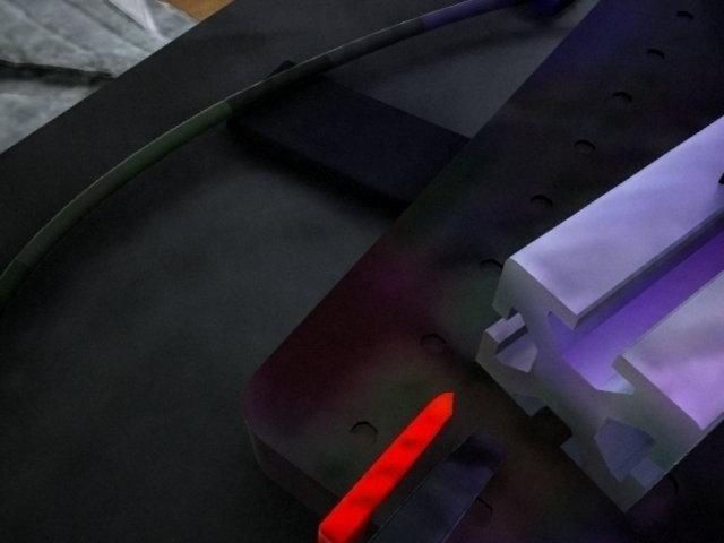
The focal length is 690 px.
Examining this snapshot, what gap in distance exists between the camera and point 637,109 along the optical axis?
19.6 centimetres

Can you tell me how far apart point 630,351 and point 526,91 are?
4.46 inches

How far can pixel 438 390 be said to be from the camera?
14.2cm

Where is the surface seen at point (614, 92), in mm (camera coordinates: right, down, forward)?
(73, -52, 200)

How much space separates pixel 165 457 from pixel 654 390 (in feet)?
0.340

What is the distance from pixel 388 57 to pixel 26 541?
0.182 m

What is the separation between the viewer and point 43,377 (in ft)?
0.542

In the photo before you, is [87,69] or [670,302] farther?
[87,69]

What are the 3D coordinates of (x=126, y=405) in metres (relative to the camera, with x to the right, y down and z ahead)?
(-0.055, 0.031, 0.161)

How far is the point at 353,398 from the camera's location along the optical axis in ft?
0.460

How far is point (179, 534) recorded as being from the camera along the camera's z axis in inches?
5.67

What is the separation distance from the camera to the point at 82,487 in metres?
0.150

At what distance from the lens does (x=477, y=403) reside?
140mm

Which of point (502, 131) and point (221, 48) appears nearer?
point (502, 131)

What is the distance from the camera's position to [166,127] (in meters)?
0.218

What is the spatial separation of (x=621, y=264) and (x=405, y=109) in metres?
0.125

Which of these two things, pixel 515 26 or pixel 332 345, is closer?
pixel 332 345
